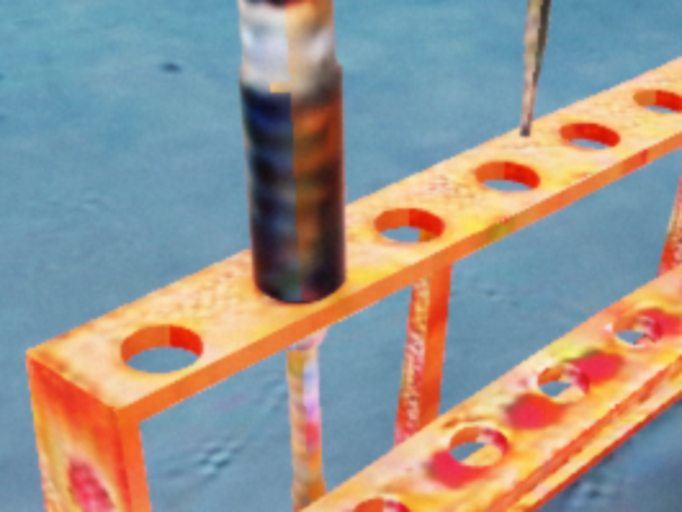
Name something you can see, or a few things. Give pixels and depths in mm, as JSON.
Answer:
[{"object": "small black screwdriver", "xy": [284, 127], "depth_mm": 177}]

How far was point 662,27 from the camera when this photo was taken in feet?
1.746

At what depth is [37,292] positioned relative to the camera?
1.159 feet

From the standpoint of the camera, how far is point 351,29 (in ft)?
1.695

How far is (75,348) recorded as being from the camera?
184 millimetres

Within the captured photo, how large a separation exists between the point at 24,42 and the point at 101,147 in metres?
0.092

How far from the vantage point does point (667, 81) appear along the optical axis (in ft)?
0.881

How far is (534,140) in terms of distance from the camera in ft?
0.795

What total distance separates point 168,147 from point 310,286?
9.62 inches

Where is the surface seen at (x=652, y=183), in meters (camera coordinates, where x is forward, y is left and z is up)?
(0.415, -0.103, 0.024)

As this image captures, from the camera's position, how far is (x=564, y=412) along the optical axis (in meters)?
0.226

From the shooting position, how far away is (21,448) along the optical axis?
0.299m

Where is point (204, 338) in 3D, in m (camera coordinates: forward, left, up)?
(0.186, 0.020, -0.012)
